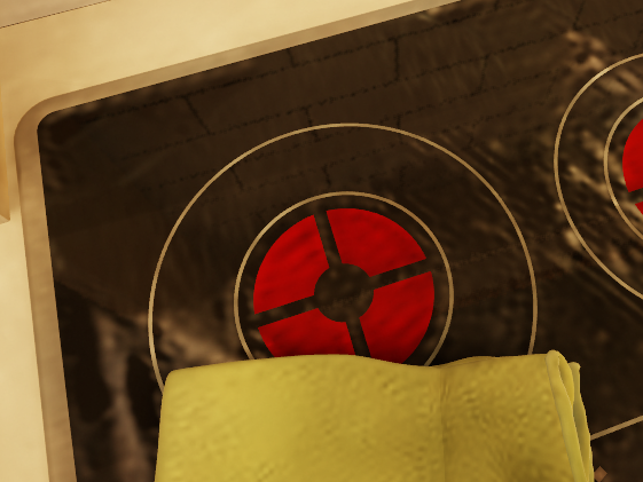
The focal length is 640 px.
Query: If I drew a straight line from pixel [22, 60] to pixel [167, 151], how long would it be, in cm? Answer in JSON.
Result: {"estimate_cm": 6.7}
Query: How far does the camera sit from pixel [22, 60], in cm? Answer in JSON.
Result: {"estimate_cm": 22.5}
Query: How far is it from pixel [358, 28] over to pixel [575, 143], in cm? Answer in JSON.
Result: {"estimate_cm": 8.2}
Query: what is distance of pixel [575, 143] to the camera
[cm] Answer in JSON.
Result: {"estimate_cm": 18.6}
Query: i need the depth for pixel [332, 216]
[cm] Answer in JSON.
Result: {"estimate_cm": 18.8}
Query: How far off is pixel [332, 216] from pixel [386, 292], in cm? Answer in JSON.
Result: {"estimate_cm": 2.8}
